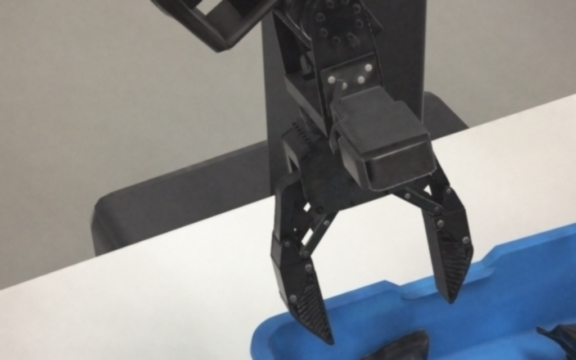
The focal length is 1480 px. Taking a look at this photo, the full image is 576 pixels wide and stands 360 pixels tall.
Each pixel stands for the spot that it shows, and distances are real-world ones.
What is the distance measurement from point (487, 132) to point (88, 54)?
5.256 feet

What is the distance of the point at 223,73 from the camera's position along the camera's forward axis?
2761 mm

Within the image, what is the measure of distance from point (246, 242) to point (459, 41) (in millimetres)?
1633

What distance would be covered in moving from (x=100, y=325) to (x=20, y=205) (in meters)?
1.352

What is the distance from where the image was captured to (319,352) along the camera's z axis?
3.552ft

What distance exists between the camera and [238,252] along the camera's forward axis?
48.62 inches

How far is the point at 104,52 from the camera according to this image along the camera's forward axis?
2831mm

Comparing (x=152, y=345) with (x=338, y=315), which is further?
(x=152, y=345)

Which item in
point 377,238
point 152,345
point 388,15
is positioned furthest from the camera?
point 388,15

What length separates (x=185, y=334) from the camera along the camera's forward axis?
116.5cm

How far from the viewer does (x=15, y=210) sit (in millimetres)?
2483

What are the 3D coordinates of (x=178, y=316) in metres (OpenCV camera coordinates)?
(-0.088, 0.109, 1.181)

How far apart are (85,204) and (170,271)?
1290 millimetres

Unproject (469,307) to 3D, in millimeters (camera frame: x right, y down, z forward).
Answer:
(136, 96, 1115)

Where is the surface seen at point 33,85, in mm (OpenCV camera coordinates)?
(-473, -175, 2758)

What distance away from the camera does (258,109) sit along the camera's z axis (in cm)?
266.9

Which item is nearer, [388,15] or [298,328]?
[298,328]

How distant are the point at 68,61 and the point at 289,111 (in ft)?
3.549

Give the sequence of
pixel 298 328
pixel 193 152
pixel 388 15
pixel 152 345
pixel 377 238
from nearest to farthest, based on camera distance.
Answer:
pixel 298 328, pixel 152 345, pixel 377 238, pixel 388 15, pixel 193 152

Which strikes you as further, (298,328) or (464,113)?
(464,113)

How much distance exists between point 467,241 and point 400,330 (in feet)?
0.359

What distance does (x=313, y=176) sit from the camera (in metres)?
0.961

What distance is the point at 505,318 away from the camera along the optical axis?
1.133 m
